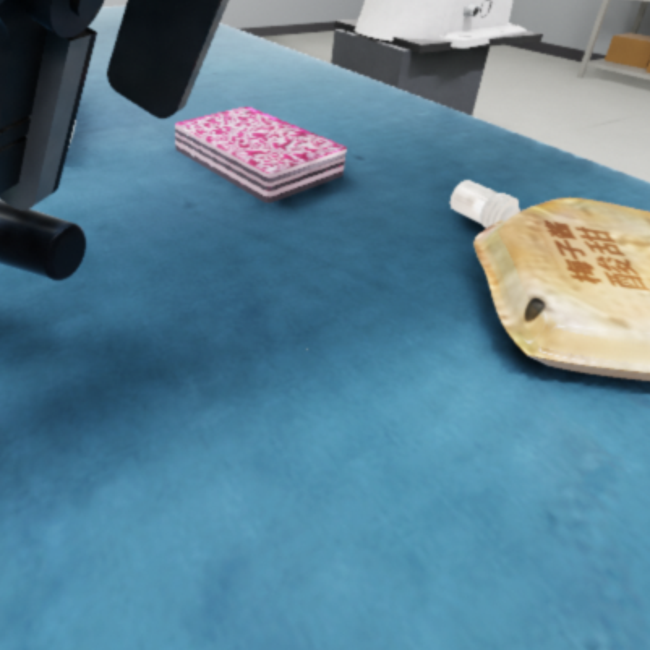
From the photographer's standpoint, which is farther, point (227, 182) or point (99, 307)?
point (227, 182)

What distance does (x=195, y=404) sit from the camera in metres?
0.158

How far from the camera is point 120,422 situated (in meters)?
0.149

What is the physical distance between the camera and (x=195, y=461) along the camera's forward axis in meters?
0.145

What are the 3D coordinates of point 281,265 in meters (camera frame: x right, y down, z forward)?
(-0.019, -0.026, 0.215)

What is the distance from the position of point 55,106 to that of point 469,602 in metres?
0.130

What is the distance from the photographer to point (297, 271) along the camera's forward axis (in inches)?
8.40

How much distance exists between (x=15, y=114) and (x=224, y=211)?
178 millimetres

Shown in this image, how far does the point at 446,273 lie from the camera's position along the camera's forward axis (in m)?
0.226

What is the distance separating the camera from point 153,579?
123mm

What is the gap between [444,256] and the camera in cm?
23.5

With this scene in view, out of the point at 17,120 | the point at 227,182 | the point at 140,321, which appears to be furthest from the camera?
the point at 227,182

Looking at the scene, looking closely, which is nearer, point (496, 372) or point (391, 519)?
point (391, 519)

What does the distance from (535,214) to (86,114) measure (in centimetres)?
29.2

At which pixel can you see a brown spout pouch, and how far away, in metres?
(555, 281), 0.196 metres

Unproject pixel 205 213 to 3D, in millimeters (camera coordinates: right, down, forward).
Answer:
(-59, -55, 240)

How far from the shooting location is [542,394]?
18.2 centimetres

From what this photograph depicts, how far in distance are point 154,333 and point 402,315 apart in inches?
3.55
